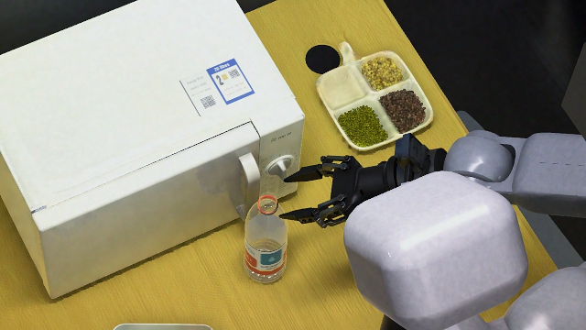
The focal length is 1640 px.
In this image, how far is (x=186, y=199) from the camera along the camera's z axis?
2480 millimetres

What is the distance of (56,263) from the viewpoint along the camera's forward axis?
8.029 ft

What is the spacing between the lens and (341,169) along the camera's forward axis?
2368 millimetres

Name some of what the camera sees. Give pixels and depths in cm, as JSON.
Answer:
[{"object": "clear water bottle", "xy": [260, 220], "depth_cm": 243.8}, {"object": "white divided dish", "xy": [344, 79], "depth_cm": 278.7}]

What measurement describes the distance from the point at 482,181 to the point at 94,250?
0.617 meters

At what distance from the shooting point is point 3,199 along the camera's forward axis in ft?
8.566

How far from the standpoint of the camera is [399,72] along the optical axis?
9.145 feet

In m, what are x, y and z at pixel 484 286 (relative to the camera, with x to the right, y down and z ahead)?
(0.184, 0.116, 1.573)

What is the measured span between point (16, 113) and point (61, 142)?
8.5 cm

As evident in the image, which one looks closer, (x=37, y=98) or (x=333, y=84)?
(x=37, y=98)

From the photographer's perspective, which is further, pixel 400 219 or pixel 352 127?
pixel 352 127

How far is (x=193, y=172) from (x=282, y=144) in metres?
0.156

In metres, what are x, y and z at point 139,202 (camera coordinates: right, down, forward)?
(-0.225, 0.054, 2.412)

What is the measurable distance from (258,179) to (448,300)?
3.061 ft

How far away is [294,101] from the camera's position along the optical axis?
2466 mm

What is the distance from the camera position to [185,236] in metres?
2.587

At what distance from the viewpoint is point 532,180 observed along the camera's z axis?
217.7 centimetres

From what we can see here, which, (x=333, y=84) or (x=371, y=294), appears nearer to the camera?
(x=371, y=294)
